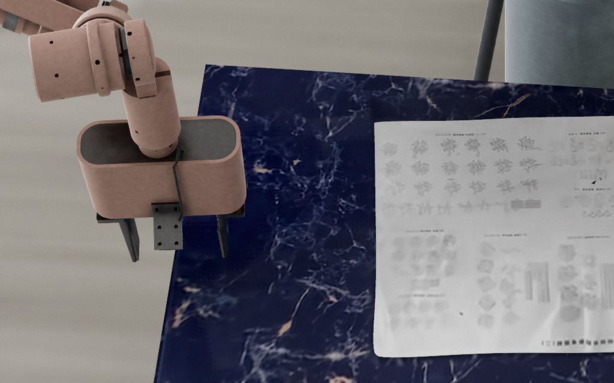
**Question:** depth check: point (167, 111) vs point (244, 87), which is farther
**Answer:** point (244, 87)

**Question:** Is point (254, 342) or is point (22, 256) the farther one from the camera?
**Answer:** point (22, 256)

**Question:** depth of point (277, 120)
Use cm.
**Answer:** 247 centimetres

**Question:** What's the camera's distance to point (207, 37), in cm?
**Answer:** 348 centimetres

